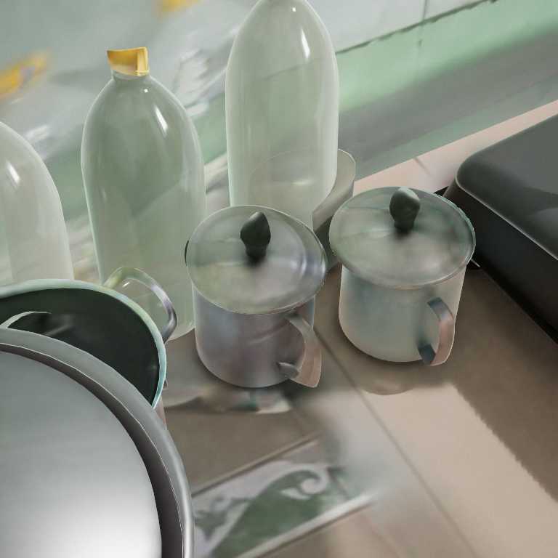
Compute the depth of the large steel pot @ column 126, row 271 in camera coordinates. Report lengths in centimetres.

approx. 83.9 cm

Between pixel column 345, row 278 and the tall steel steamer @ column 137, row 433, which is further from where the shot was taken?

pixel column 345, row 278

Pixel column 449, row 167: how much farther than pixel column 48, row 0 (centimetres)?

approx. 34.5 cm

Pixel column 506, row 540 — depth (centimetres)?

approx. 85.9 cm

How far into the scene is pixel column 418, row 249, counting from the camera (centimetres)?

approx. 89.7 cm

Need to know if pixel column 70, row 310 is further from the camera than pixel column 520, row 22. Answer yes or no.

no

